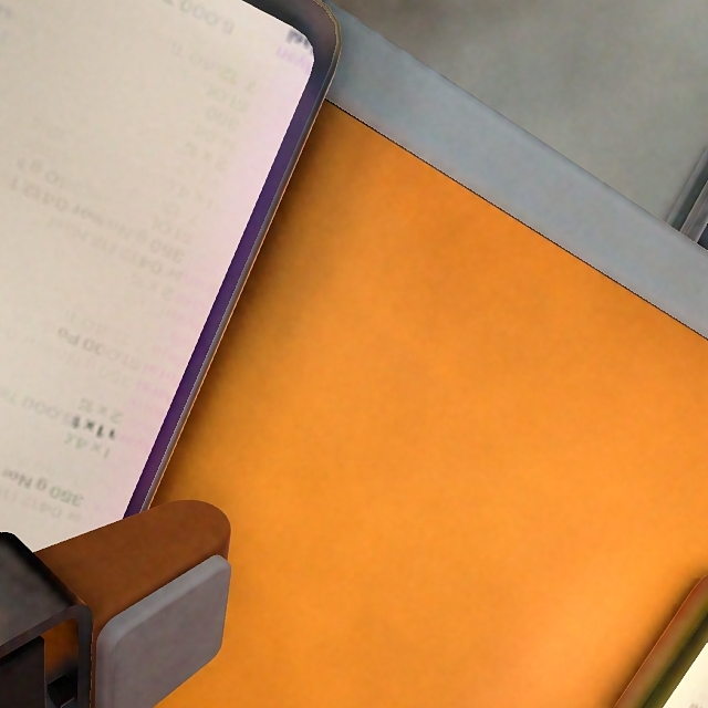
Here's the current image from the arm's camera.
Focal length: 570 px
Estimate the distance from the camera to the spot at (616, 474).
approx. 16.4cm
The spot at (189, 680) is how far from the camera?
approx. 16.1cm
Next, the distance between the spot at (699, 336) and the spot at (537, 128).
approx. 93.5cm
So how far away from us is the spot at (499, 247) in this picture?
approx. 15.0cm
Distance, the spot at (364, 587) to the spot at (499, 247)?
approx. 10.2cm
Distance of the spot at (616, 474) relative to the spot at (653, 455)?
approx. 1.2cm
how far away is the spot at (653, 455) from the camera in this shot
approx. 16.4cm
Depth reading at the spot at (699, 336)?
approx. 16.0cm
